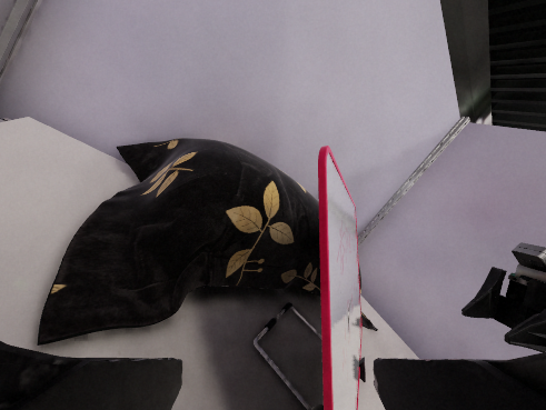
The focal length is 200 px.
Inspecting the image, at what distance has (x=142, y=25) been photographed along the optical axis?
0.39 meters

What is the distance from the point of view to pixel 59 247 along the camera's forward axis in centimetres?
21.4

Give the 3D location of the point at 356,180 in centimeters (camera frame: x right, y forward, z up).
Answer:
(35.6, 83.6, 10.3)

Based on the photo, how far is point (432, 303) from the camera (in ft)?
2.45

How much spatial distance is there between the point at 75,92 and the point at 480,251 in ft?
4.10

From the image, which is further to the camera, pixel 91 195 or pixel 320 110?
pixel 320 110

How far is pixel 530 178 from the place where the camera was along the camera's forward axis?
2.301 feet

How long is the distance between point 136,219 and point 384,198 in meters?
1.02

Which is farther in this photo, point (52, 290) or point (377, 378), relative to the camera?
point (52, 290)

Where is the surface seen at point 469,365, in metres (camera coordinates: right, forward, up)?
(0.046, 0.046, -0.038)

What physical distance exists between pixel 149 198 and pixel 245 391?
0.890ft

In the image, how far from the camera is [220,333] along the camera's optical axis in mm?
252

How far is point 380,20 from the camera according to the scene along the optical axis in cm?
56.3

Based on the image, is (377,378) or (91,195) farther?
(91,195)

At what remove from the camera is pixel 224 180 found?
0.29 meters

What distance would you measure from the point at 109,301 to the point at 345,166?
76.7 centimetres

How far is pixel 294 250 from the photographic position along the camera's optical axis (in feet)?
1.24

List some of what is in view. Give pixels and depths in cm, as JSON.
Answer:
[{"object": "whiteboard", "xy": [325, 155], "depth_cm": 14.1}, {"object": "black patterned cushion", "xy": [197, 191], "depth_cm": 26.8}]
